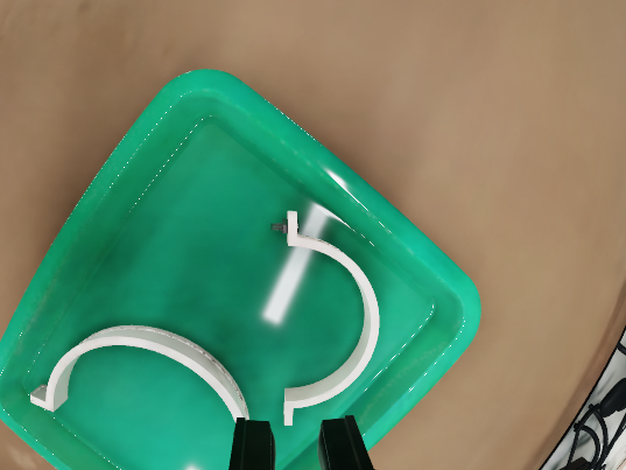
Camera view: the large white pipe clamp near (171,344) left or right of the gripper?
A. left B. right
A
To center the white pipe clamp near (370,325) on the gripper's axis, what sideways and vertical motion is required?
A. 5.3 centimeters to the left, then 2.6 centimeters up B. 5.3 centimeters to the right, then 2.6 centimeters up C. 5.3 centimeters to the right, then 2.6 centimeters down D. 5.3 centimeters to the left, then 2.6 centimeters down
B
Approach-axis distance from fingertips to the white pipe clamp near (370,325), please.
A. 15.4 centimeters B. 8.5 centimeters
B
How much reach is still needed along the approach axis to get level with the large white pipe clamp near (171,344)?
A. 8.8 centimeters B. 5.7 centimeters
A
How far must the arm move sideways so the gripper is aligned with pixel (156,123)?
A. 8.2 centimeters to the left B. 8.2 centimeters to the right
A
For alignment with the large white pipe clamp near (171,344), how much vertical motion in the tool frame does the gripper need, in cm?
1.1 centimeters up.
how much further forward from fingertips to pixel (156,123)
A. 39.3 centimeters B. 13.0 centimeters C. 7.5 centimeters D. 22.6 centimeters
C
